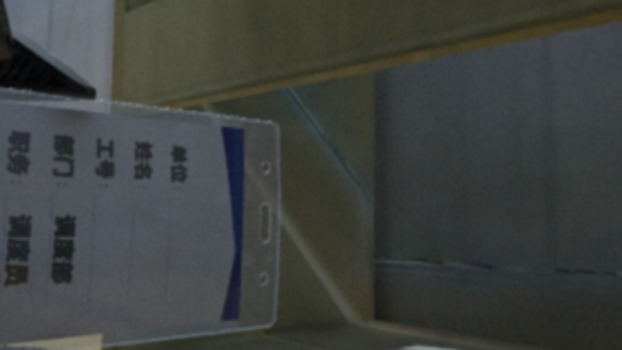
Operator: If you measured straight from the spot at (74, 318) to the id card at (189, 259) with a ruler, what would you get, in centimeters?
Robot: roughly 4.2 centimeters
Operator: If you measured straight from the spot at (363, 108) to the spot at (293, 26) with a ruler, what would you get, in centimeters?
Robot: roughly 22.8 centimeters
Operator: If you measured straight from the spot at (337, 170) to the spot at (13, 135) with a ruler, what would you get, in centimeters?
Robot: roughly 29.1 centimeters
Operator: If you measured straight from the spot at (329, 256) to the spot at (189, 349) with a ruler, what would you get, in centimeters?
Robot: roughly 12.0 centimeters
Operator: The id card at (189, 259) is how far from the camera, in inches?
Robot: roughly 8.9 inches
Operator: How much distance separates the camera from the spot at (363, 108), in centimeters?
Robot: roughly 48.0 centimeters
